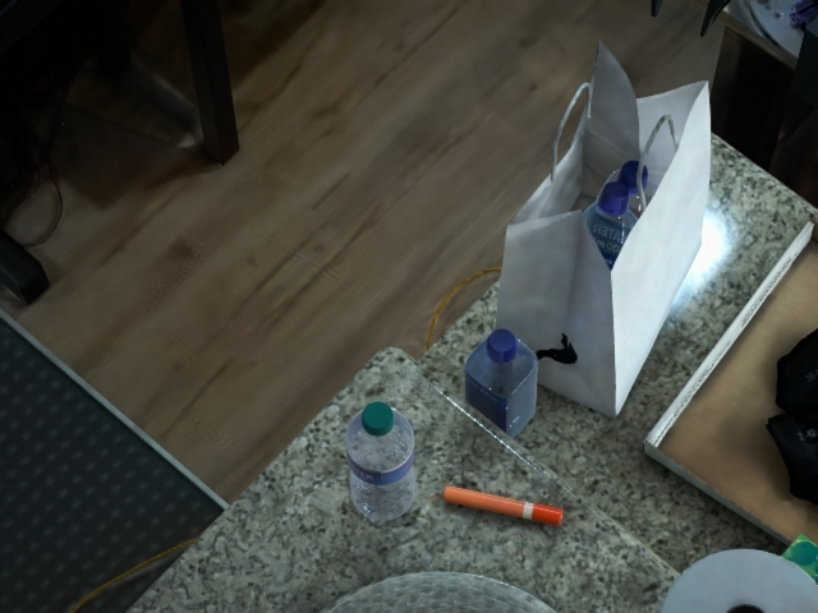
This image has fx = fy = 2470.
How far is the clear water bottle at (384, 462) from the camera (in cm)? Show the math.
True size ≈ 6.0 cm
Edges: (349, 464), (412, 462)
Size in the image = sqrt((412 - 349)^2 + (464 - 462)^2) = 63 px
Distance = focal length * true size / size in the image = 2470 * 6.0 / 63 = 235.2 cm
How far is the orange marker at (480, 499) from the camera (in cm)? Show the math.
True size ≈ 8.9 cm
Edges: (443, 492), (532, 511)
Size in the image = sqrt((532 - 443)^2 + (511 - 492)^2) = 91 px
Distance = focal length * true size / size in the image = 2470 * 8.9 / 91 = 241.6 cm
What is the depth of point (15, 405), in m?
3.573
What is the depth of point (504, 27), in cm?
381.9
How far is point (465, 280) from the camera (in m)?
3.613
